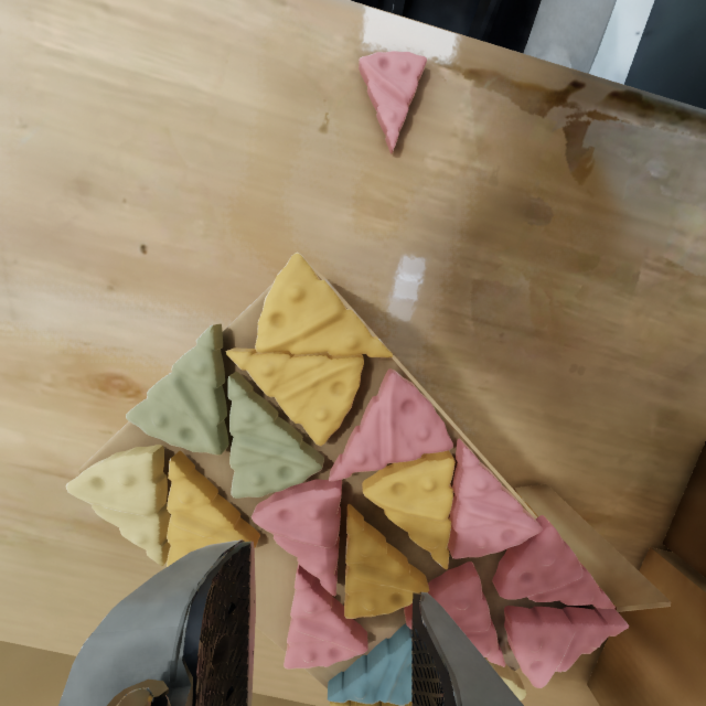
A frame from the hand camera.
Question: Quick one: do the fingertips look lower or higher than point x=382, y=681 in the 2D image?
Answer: higher

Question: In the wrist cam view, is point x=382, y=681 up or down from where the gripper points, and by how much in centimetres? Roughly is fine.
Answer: down: 6 cm

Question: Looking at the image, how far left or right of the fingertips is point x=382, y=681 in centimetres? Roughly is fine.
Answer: right: 2 cm

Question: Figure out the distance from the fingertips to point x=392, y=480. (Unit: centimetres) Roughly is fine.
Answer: roughly 4 cm

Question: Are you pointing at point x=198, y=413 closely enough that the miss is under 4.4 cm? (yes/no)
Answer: no

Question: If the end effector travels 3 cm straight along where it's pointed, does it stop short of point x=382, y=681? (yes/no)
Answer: yes

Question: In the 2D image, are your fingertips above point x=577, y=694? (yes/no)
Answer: yes

